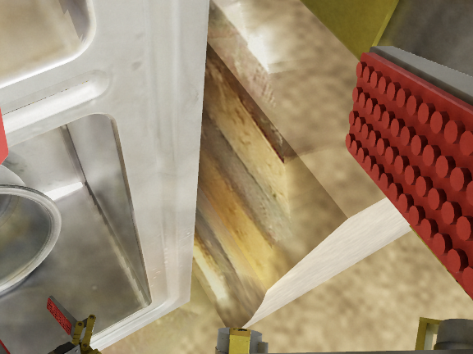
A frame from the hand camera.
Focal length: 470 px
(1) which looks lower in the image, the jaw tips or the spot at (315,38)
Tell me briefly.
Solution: The jaw tips are lower in the image.
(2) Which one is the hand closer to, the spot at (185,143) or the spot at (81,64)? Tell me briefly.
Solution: I'd say the spot at (81,64).
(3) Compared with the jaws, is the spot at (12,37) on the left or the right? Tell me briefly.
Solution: Left, as far as I can tell.
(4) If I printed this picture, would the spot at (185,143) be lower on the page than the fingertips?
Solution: Yes.
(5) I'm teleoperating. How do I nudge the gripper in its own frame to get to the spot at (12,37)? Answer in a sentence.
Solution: It's 9.0 cm left, 1.5 cm down and 16.5 cm forward in the gripper's frame.
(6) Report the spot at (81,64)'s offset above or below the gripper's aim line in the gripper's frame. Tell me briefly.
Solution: Move the gripper 2.9 cm down.
